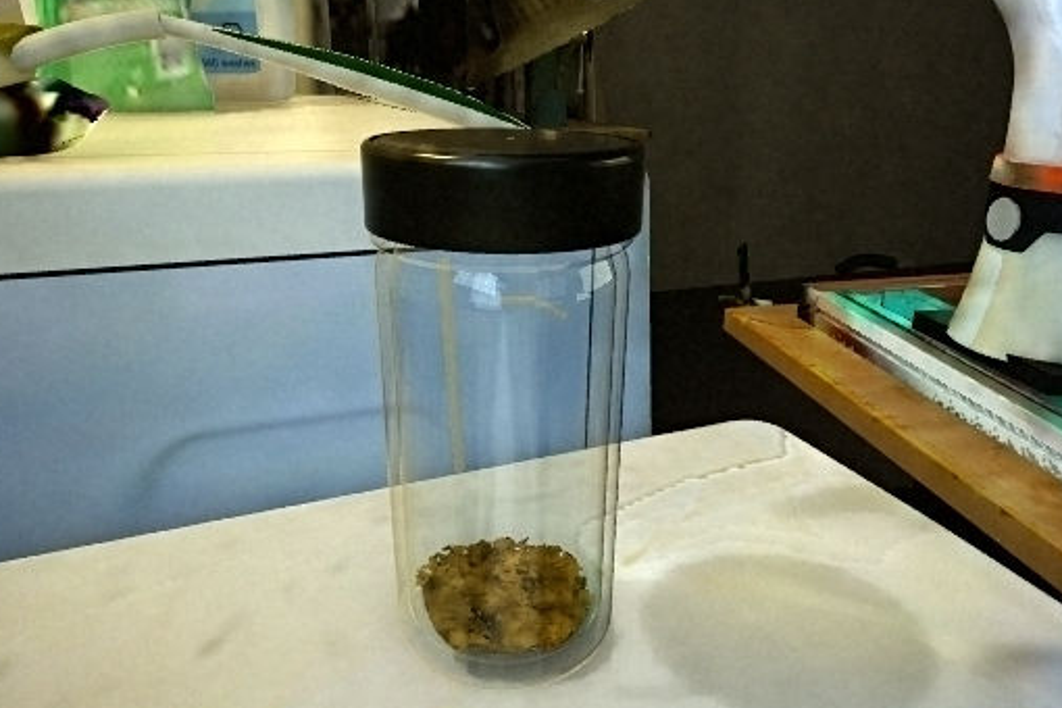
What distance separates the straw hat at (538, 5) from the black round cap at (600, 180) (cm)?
144.8 cm
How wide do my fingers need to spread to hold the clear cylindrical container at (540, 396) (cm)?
4.4 cm
